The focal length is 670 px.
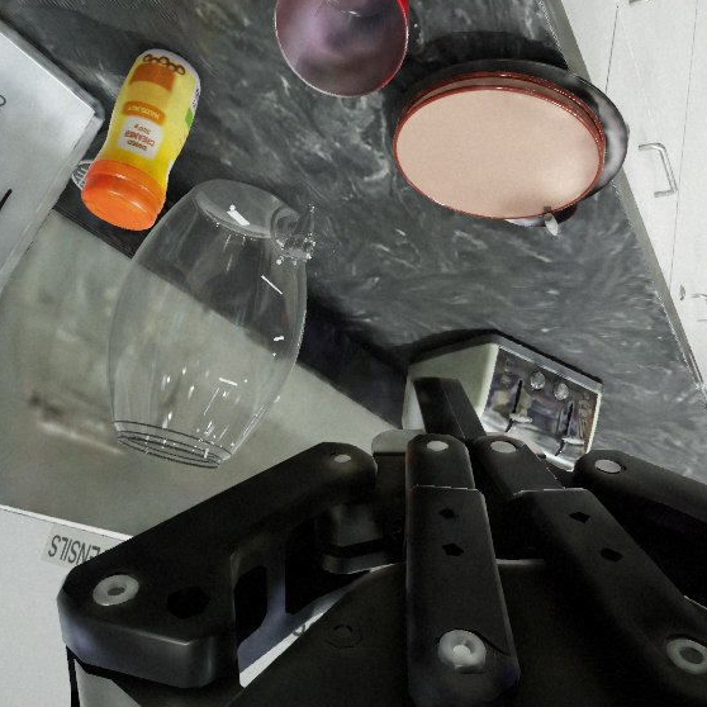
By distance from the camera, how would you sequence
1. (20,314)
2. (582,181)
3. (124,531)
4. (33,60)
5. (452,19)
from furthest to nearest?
(124,531) > (20,314) > (33,60) > (582,181) > (452,19)

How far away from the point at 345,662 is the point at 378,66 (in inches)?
21.98

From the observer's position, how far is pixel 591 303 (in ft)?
3.177

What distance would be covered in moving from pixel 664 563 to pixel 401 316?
3.443 feet

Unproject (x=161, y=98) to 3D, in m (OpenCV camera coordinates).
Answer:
(-0.186, -0.246, 0.649)

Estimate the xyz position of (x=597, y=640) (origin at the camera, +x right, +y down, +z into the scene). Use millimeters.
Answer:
(30, 35, 82)

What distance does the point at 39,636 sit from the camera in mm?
278

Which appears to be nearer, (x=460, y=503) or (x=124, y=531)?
(x=460, y=503)

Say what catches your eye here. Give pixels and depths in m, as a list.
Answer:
- yellow bottle [157,77]: 0.653 m
- clear glass container [221,359]: 0.762 m
- bowl [350,50]: 0.578 m

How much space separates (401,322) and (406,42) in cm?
69.8

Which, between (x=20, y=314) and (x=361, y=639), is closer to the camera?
(x=361, y=639)

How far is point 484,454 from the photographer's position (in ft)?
0.408

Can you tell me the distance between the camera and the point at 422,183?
70.6cm

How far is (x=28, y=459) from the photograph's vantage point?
2.634ft

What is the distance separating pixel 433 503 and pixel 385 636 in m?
0.022

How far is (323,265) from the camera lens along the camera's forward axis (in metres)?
1.048

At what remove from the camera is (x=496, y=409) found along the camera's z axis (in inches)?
43.49

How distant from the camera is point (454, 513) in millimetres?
98
